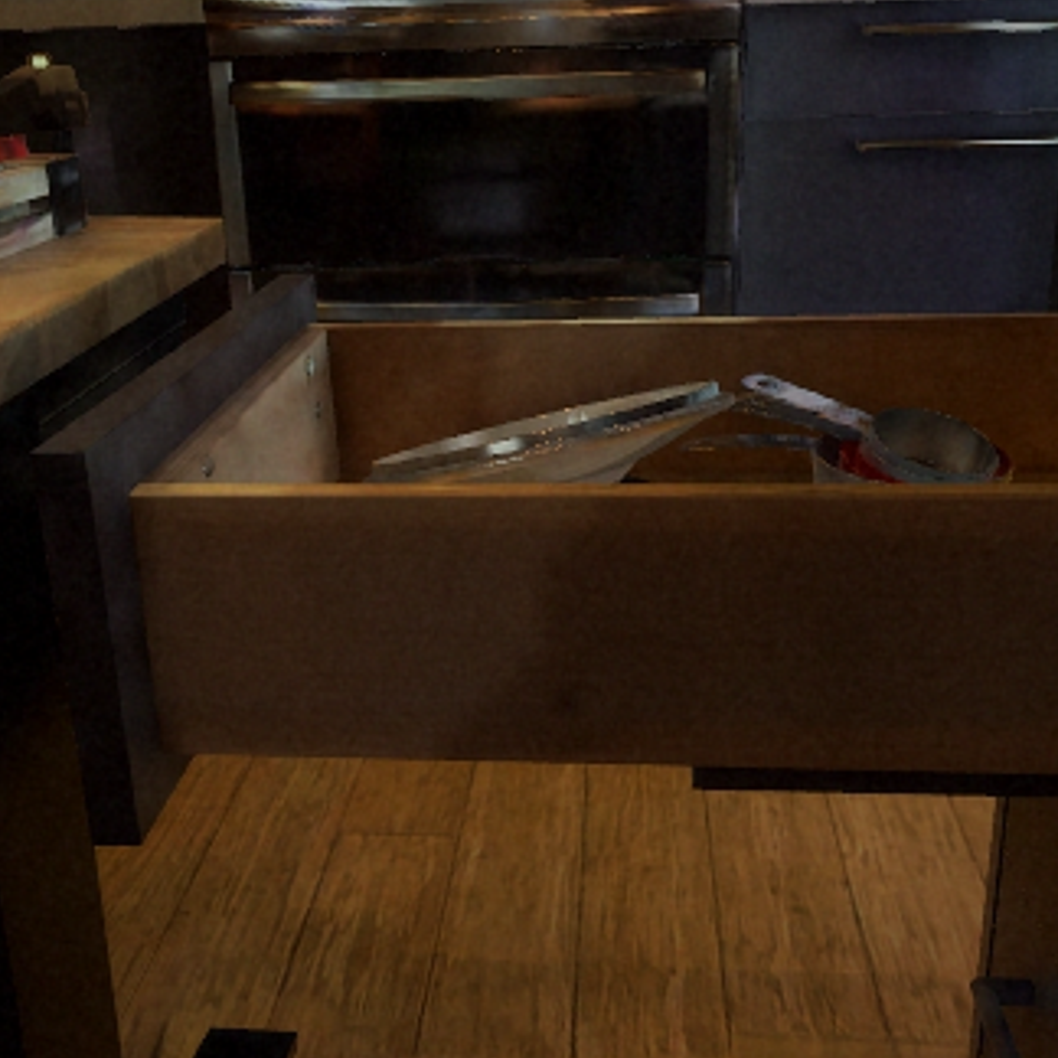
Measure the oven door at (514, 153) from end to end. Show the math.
True span ≈ 73.0 cm
Endpoints: (219, 160), (734, 149)
Span in the image = sqrt((734 - 219)^2 + (160 - 149)^2) = 515 px
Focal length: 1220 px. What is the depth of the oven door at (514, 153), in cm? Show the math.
Distance = focal length * true span / span in the image = 1220 * 73.0 / 515 = 172.9 cm
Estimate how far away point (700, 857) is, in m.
1.297
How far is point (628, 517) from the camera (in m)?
0.415
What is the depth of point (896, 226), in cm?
178.2
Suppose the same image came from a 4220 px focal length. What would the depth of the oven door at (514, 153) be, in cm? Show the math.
Distance = focal length * true span / span in the image = 4220 * 73.0 / 515 = 598.2 cm
